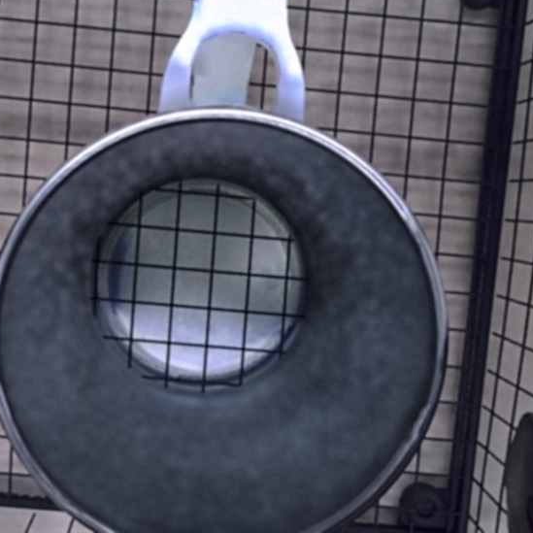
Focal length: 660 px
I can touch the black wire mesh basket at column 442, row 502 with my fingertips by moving 86 millimeters to the right, 111 millimeters down and 82 millimeters forward.
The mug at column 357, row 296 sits 84 millimeters from the gripper's fingertips.
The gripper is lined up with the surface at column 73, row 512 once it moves 24 millimeters to the left and 26 millimeters down.
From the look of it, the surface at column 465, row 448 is 228 millimeters from the camera.
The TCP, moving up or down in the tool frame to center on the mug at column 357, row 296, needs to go 18 millimeters down.
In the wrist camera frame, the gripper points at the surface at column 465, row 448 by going down.
